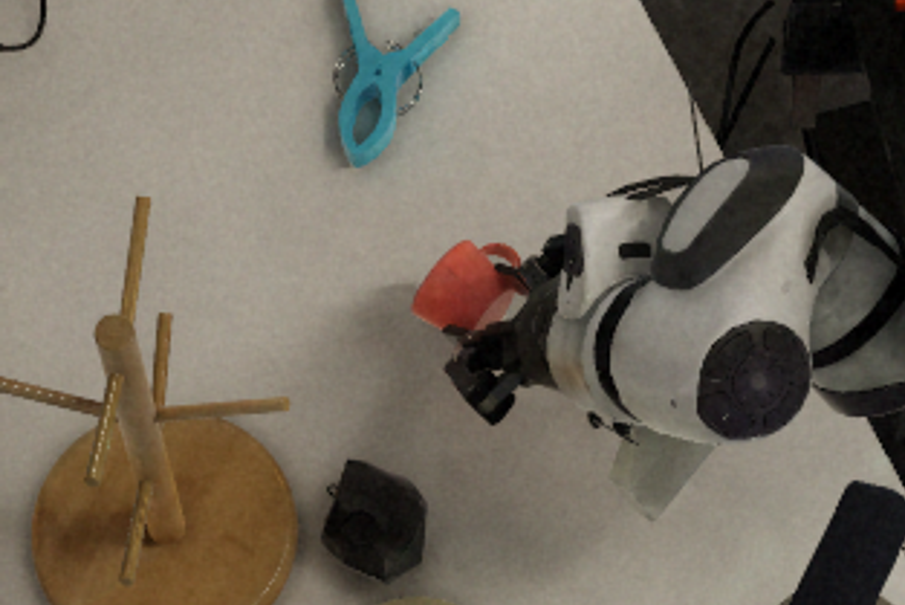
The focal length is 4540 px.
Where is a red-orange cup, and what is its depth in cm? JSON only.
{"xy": [446, 290], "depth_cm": 281.2}
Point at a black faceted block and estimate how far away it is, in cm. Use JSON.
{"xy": [374, 513], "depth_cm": 281.6}
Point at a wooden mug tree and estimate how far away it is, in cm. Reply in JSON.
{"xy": [183, 505], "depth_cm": 285.1}
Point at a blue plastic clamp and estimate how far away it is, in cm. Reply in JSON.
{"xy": [383, 79], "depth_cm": 295.0}
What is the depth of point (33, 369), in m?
2.89
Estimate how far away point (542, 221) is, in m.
2.95
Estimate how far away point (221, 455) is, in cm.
286.4
